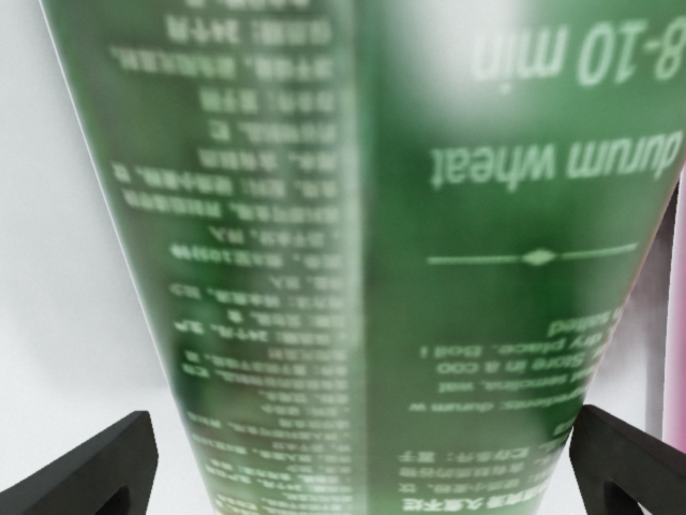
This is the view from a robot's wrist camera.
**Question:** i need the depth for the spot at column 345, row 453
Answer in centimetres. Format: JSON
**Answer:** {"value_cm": 10.4}

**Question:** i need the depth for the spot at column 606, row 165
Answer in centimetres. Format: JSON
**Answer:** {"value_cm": 6.5}

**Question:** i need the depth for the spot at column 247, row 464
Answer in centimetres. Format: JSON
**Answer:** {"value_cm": 11.1}

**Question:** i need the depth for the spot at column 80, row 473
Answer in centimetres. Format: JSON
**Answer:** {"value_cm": 8.2}

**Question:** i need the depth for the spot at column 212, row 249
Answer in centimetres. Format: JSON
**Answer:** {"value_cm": 7.7}

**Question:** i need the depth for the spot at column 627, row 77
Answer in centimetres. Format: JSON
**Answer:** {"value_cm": 5.9}

